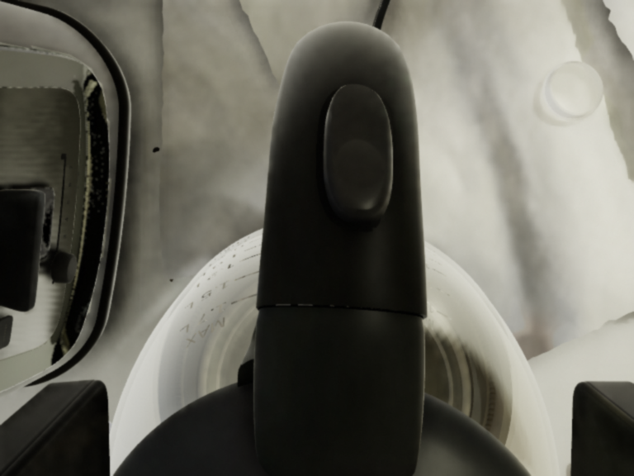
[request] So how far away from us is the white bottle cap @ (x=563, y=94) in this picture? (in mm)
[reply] 301
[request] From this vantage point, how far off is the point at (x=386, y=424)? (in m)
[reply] 0.130
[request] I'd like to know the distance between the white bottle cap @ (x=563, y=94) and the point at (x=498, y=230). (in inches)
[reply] 2.7
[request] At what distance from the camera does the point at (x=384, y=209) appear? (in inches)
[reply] 5.3
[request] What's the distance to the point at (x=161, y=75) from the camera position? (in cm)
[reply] 33.3
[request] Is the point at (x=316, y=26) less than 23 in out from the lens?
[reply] yes
